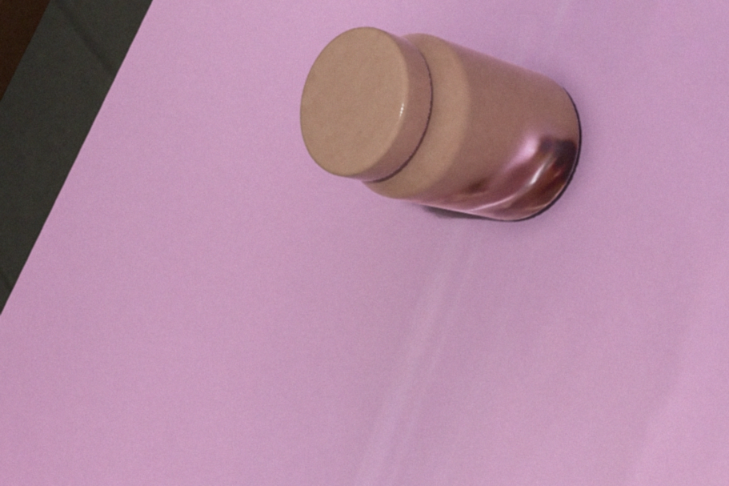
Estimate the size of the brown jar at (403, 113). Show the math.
Physical size ≈ 10.7 cm
Edges: (305, 81), (572, 170)
Size in pixels = √((572 − 305)² + (170 − 81)²) = 281 px
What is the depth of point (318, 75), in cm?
48.5
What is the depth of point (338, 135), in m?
0.474
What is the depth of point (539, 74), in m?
0.525
